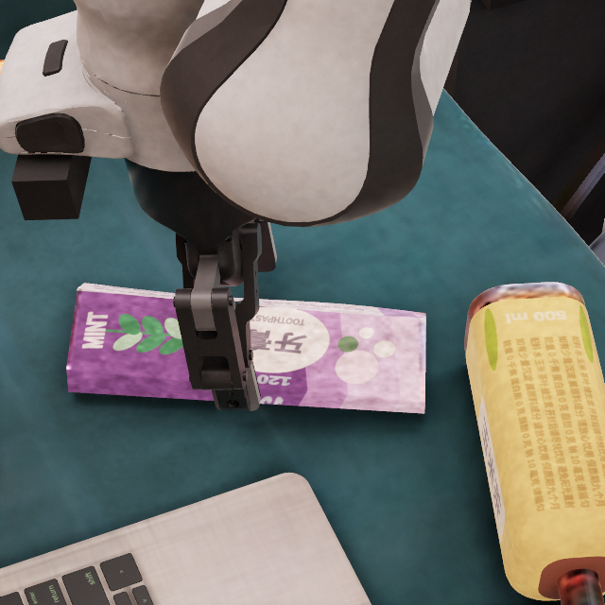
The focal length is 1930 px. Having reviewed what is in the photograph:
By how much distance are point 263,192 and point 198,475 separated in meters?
0.289

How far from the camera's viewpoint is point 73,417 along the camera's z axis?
0.975m

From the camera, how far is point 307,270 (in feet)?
3.418

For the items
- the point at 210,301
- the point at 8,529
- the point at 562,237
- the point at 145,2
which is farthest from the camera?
the point at 562,237

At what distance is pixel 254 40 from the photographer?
661 millimetres

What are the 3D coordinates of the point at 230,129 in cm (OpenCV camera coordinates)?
(-2.6, -6.1, 68.1)

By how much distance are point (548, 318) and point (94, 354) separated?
0.748ft

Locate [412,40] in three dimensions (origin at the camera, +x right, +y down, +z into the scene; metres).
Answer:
(0.037, -0.088, 0.650)

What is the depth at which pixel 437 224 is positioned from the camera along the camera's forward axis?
1065 mm

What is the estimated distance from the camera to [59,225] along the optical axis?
106.1 centimetres

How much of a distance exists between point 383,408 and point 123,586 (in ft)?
0.537

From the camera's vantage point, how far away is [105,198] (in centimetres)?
107.4

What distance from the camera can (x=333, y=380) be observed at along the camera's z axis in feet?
3.172

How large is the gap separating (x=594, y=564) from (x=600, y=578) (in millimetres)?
12

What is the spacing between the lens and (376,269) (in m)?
1.043

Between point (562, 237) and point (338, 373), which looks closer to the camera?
point (338, 373)

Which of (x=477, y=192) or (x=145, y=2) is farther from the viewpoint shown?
(x=477, y=192)

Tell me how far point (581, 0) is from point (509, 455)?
1.441ft

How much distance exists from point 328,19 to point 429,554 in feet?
1.171

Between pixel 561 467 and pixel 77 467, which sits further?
pixel 77 467

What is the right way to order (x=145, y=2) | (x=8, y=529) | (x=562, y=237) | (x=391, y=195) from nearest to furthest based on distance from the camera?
(x=391, y=195), (x=145, y=2), (x=8, y=529), (x=562, y=237)

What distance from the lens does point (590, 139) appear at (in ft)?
4.424

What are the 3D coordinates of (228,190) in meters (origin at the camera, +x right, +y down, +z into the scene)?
(-0.027, -0.041, 0.704)
